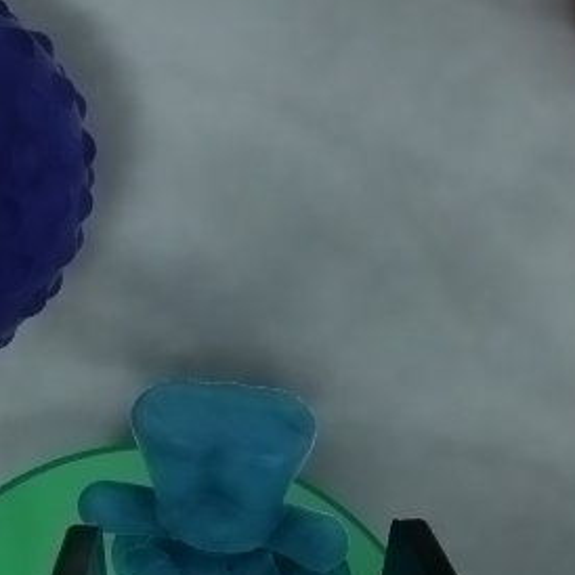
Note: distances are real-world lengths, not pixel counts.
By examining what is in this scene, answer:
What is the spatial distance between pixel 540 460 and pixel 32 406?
164mm

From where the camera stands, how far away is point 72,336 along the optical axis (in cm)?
17.0

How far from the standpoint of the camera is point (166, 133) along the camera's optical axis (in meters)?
0.15

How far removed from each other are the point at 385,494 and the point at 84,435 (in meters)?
0.10

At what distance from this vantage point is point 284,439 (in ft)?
0.47

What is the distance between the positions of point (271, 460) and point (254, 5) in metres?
0.11

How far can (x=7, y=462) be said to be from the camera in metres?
0.19

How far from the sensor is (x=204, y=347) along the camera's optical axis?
0.563 ft

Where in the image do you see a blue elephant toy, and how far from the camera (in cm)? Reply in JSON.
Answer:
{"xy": [200, 445], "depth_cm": 13.9}

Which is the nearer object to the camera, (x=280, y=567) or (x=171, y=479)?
(x=171, y=479)

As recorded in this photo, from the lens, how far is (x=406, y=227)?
15.9 centimetres

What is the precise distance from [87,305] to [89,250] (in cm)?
1.6

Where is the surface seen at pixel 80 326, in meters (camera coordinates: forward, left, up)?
(0.168, 0.058, -0.010)

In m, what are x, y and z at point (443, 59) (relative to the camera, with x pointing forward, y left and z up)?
(0.144, -0.039, 0.056)

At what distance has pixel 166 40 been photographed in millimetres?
141

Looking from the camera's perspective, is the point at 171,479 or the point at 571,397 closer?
the point at 171,479

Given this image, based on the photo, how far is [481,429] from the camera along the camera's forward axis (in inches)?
7.20
